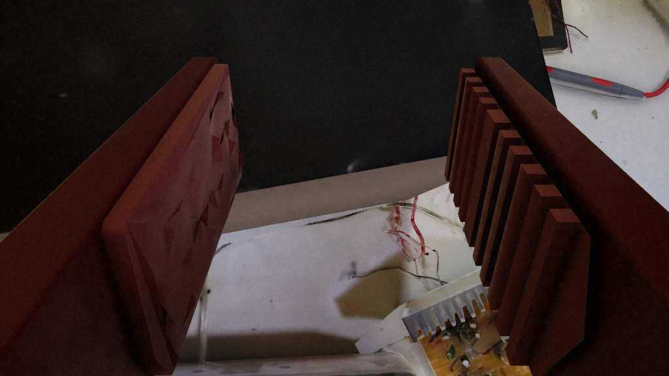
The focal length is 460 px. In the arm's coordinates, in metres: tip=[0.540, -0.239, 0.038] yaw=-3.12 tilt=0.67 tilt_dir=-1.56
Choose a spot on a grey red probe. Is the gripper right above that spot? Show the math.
Grey red probe: at (574, 81)
Going straight down, the gripper lands at: (342, 166)
Error right in the picture: about 0.189 m
Error up in the picture: about 0.101 m
Picture right, in the arm's axes = (cos(yaw), sin(yaw)) = (cos(-3.12), sin(-3.12)) = (-1.000, -0.022)
Picture up, in the arm's axes = (-sin(yaw), cos(yaw)) = (0.022, -1.000)
Move = error right * picture right + error up * picture up = 0.189 * (-1.000, -0.022) + 0.101 * (0.022, -1.000) = (-0.187, -0.105) m
New position = tip + move = (0.540, -0.239) + (-0.187, -0.105) = (0.353, -0.344) m
Length of the move = sqrt((-0.187)^2 + (-0.105)^2) = 0.214 m
Lined up (within 0.02 m)? 0.214 >= 0.02, so no
